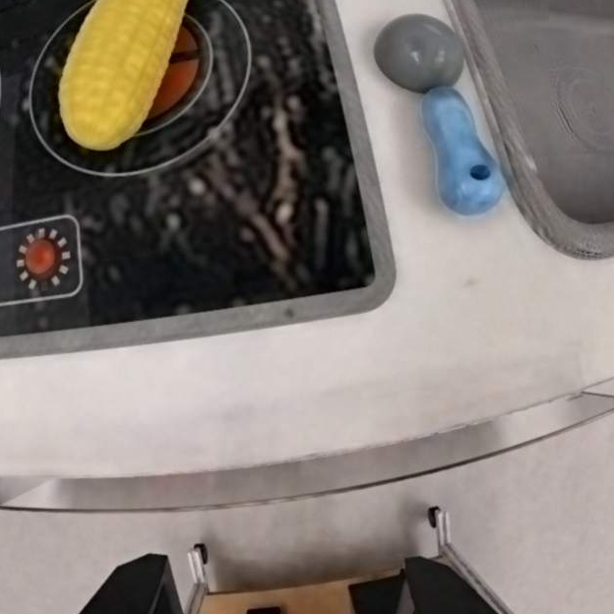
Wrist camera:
The distance from the camera to the blue-handled toy located at (467, 189) is 13.6 centimeters.
In the depth comparison of the yellow corn cob located at (125, 71) and point (63, 434), the closer one is the yellow corn cob located at (125, 71).
The camera is separated from point (411, 246) by 15.2 centimeters.
When point (552, 258) and point (449, 607) are compared by camera distance, the farther is point (552, 258).
